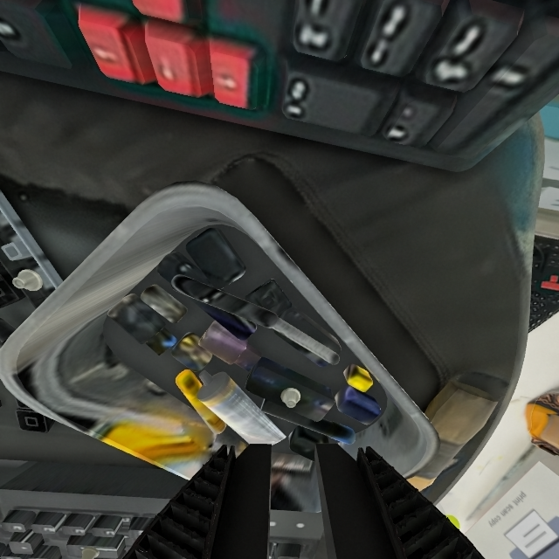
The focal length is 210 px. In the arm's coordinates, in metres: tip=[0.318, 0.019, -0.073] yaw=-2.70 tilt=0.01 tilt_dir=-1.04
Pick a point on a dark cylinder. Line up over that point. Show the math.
Dark cylinder: pixel (314, 399)
Spot straight below the gripper: (290, 399)
Offset right in the image ≈ 0.014 m
Offset up in the image ≈ -0.006 m
Image right, in the arm's axes = (cos(yaw), sin(yaw)) = (cos(-2.70), sin(-2.70)) = (-0.904, -0.427)
Image up, in the arm's axes = (-sin(yaw), cos(yaw)) = (0.427, -0.904)
Move = offset right · image right + offset up · image up = 0.014 · (-0.904, -0.427) + (-0.006) · (0.427, -0.904) = (-0.015, -0.001) m
Target = tip + move = (0.318, 0.019) + (-0.015, -0.001) = (0.303, 0.018) m
Length of the move = √((-0.015)² + (-0.001)²) = 0.015 m
Already lined up (within 0.02 m)? 0.015 < 0.02, so yes
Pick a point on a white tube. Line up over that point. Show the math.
White tube: pixel (252, 422)
Spot straight below the gripper: (290, 399)
Offset right in the image ≈ -0.021 m
Offset up in the image ≈ -0.022 m
Image right, in the arm's axes = (cos(yaw), sin(yaw)) = (cos(-2.70), sin(-2.70)) = (-0.904, -0.427)
Image up, in the arm's axes = (-sin(yaw), cos(yaw)) = (0.427, -0.904)
Move = offset right · image right + offset up · image up = -0.021 · (-0.904, -0.427) + (-0.022) · (0.427, -0.904) = (0.010, 0.029) m
Target = tip + move = (0.318, 0.019) + (0.010, 0.029) = (0.328, 0.048) m
Length of the move = √(0.010² + 0.029²) = 0.031 m
Already lined up (within 0.02 m)? 0.031 ≥ 0.02, so no
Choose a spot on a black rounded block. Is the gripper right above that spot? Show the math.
Black rounded block: pixel (211, 244)
Spot straight below the gripper: (290, 399)
Offset right in the image ≈ -0.037 m
Offset up in the image ≈ 0.081 m
Image right, in the arm's axes = (cos(yaw), sin(yaw)) = (cos(-2.70), sin(-2.70)) = (-0.904, -0.427)
Image up, in the arm's axes = (-sin(yaw), cos(yaw)) = (0.427, -0.904)
Move = offset right · image right + offset up · image up = -0.037 · (-0.904, -0.427) + 0.081 · (0.427, -0.904) = (0.068, -0.057) m
Target = tip + move = (0.318, 0.019) + (0.068, -0.057) = (0.386, -0.038) m
Length of the move = √(0.068² + (-0.057)²) = 0.089 m
Lined up (within 0.02 m)? 0.089 ≥ 0.02, so no
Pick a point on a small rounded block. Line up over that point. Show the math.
Small rounded block: pixel (172, 311)
Spot straight below the gripper: (290, 399)
Offset right in the image ≈ -0.059 m
Offset up in the image ≈ 0.048 m
Image right, in the arm's axes = (cos(yaw), sin(yaw)) = (cos(-2.70), sin(-2.70)) = (-0.904, -0.427)
Image up, in the arm's axes = (-sin(yaw), cos(yaw)) = (0.427, -0.904)
Move = offset right · image right + offset up · image up = -0.059 · (-0.904, -0.427) + 0.048 · (0.427, -0.904) = (0.074, -0.018) m
Target = tip + move = (0.318, 0.019) + (0.074, -0.018) = (0.392, 0.001) m
Length of the move = √(0.074² + (-0.018)²) = 0.076 m
Already lined up (within 0.02 m)? 0.076 ≥ 0.02, so no
